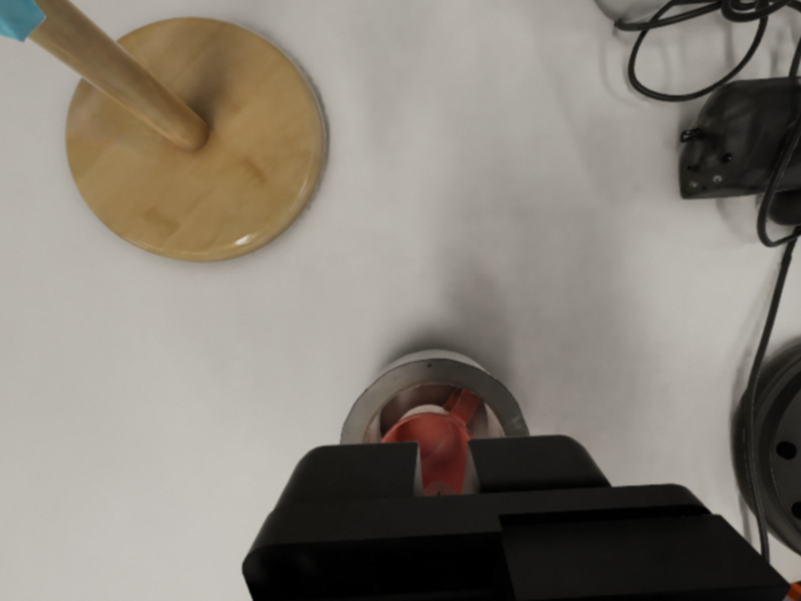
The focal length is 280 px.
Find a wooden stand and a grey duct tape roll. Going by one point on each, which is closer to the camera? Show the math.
Wooden stand: pixel (166, 165), depth: about 18.3 cm
Grey duct tape roll: pixel (468, 375), depth: about 15.0 cm
Compare the depths: 15.0 < 18.3
Closer: grey duct tape roll
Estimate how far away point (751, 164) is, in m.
0.162
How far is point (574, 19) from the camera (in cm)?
20.8
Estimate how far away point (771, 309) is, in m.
0.200
